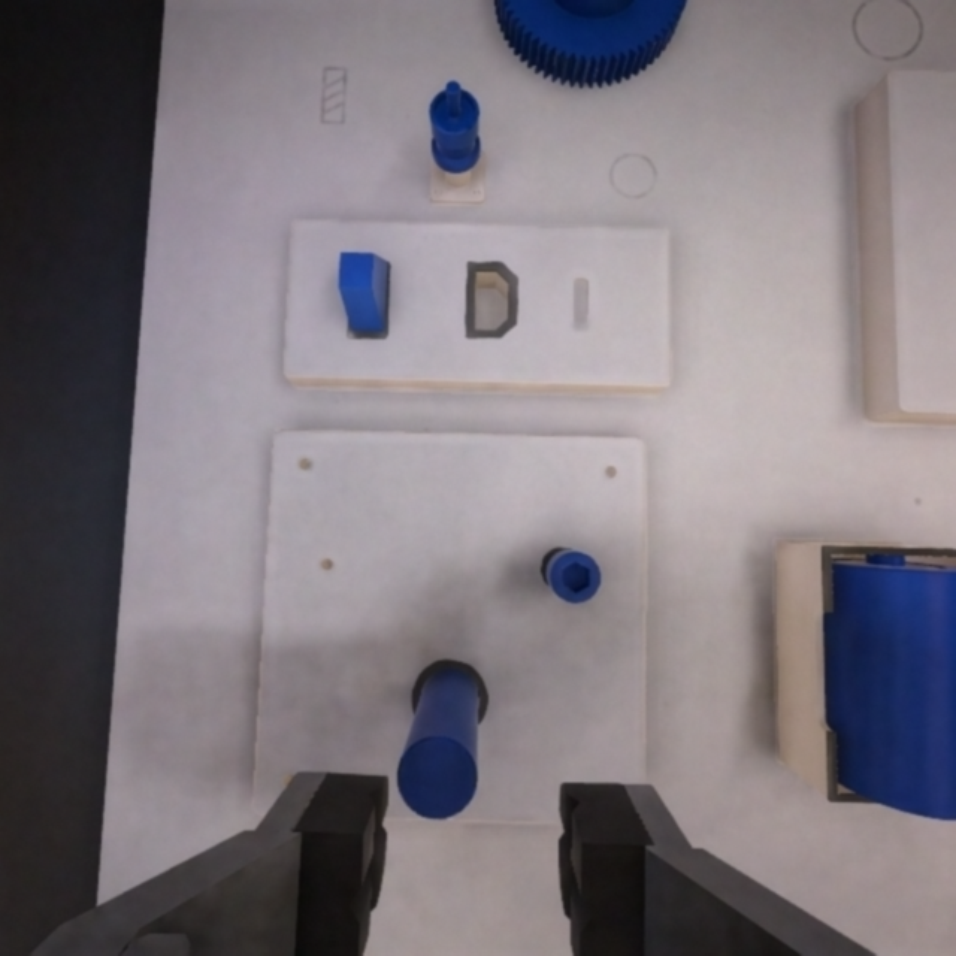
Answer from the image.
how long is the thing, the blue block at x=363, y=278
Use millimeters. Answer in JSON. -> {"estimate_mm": 22}
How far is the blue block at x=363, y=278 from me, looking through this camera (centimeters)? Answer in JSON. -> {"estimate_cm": 12.7}
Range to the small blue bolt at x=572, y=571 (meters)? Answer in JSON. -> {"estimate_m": 0.124}
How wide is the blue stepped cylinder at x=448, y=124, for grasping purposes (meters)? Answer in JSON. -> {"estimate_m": 0.013}
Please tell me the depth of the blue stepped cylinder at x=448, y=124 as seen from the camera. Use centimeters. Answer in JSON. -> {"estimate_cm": 13.0}
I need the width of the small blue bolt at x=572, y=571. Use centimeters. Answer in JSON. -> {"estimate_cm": 1.3}
